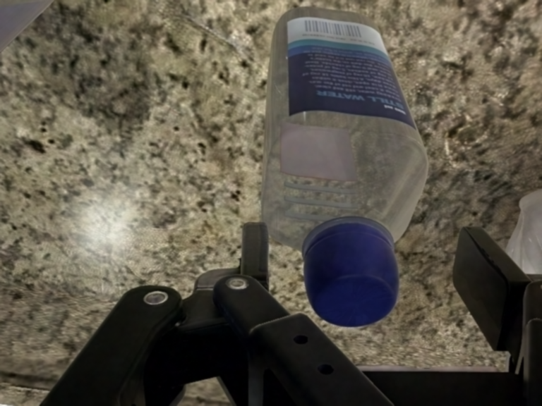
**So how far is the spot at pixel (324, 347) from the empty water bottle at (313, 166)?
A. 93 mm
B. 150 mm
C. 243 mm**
A.

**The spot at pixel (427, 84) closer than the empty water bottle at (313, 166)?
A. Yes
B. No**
B.

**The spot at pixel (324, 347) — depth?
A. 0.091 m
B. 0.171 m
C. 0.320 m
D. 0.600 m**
A.

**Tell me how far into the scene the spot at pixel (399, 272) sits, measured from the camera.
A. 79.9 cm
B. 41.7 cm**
B.

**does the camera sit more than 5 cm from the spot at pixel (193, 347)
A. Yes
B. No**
A.

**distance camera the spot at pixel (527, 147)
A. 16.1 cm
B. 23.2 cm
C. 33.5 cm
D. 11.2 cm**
C.

